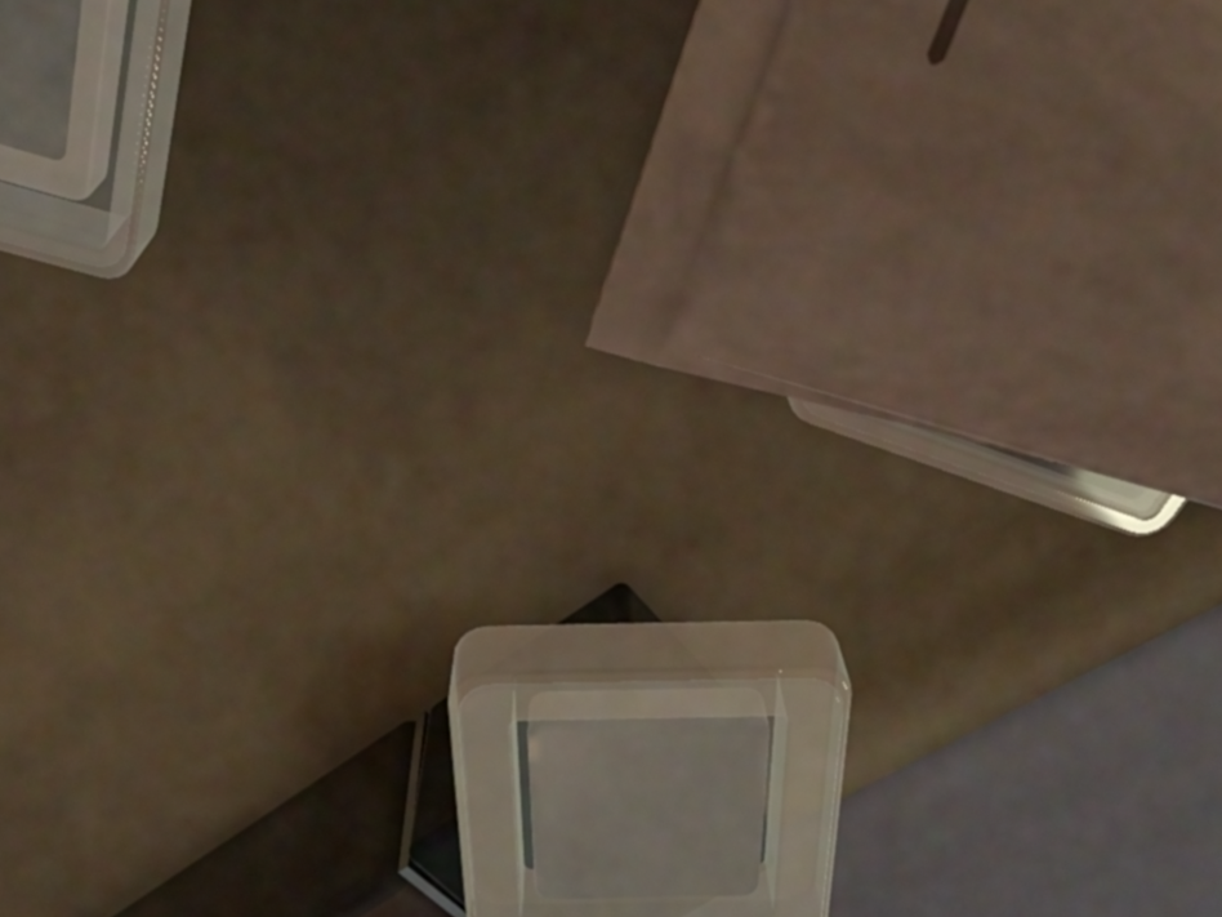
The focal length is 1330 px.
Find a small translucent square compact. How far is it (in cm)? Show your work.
Pixel: (643, 733)
Endpoints: (456, 795), (841, 788)
Apparent size = sqrt((841 - 456)^2 + (795 - 788)^2) = 385 px
Actual size: about 4.2 cm
Depth = focal length * actual size / apparent size = 1330 * 4.2 / 385 = 14.5 cm
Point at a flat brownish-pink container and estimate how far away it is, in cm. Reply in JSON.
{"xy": [963, 38], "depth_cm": 11.1}
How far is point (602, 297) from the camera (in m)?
0.126
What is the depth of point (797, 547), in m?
0.177
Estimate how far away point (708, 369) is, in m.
0.130
